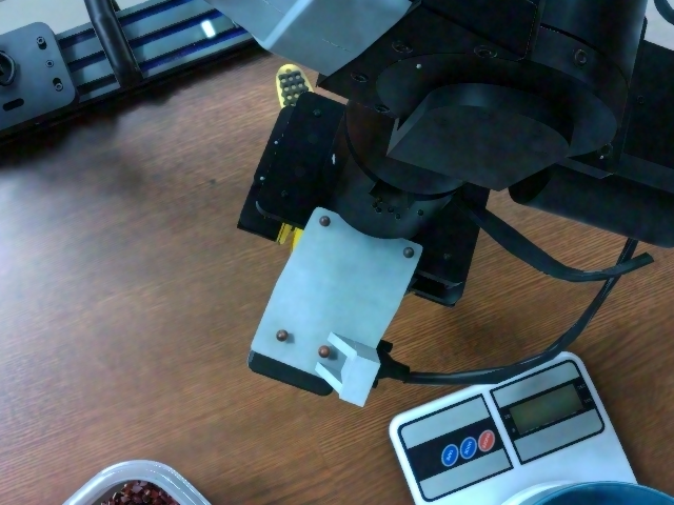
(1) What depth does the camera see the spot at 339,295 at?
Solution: 288 mm
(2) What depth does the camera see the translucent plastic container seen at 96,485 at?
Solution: 415 mm
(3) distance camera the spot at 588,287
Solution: 522 mm
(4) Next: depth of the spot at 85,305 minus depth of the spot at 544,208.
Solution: 268 mm
